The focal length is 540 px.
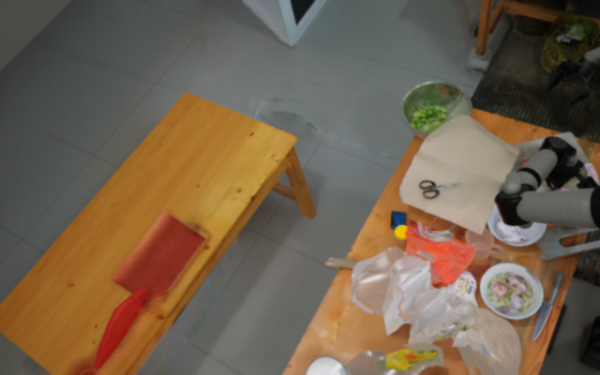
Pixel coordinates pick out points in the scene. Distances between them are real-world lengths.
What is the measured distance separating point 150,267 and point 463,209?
1093 millimetres

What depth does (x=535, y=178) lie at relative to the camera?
1.27 m

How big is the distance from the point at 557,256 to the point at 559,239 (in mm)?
55

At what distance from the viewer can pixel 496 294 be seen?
1462mm

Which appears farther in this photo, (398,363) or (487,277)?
(487,277)

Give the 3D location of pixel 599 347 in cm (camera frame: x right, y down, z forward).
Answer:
(99.3, 53.0, 177.9)

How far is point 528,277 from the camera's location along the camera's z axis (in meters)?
1.48

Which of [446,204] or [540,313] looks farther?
[446,204]

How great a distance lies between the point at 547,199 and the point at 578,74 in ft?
2.14

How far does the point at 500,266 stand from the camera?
150.3 cm

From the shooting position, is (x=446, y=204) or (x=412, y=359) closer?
(x=412, y=359)

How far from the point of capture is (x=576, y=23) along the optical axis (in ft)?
8.66

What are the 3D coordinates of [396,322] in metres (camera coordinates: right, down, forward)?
(0.252, 0.356, 1.409)

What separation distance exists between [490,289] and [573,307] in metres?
0.71

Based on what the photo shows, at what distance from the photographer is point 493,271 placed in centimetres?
150.5

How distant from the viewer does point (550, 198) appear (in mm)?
1091

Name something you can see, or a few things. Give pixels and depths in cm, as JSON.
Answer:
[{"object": "beige sheet", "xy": [478, 174], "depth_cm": 160.4}, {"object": "white plastic bag", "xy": [386, 278], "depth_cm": 149.5}, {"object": "translucent plastic bag", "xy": [453, 320], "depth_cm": 131.6}, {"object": "flat red square", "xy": [160, 254], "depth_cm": 193.6}]

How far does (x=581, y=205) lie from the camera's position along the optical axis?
3.358 feet
